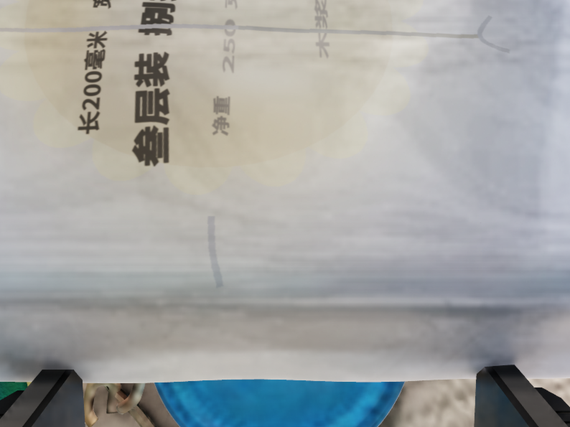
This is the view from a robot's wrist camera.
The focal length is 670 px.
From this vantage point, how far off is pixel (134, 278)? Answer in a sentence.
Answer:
In camera coordinates, pixel (134, 278) has a depth of 104 millimetres.
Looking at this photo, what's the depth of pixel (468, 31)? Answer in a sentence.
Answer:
The estimated depth of pixel (468, 31) from the camera is 130 millimetres.
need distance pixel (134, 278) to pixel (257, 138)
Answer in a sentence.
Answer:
The distance separating pixel (134, 278) and pixel (257, 138) is roughly 31 millimetres.
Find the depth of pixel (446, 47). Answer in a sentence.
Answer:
From the lens, pixel (446, 47) is about 127 millimetres away.
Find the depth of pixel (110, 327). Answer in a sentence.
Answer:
Pixel (110, 327) sits 116 millimetres from the camera.
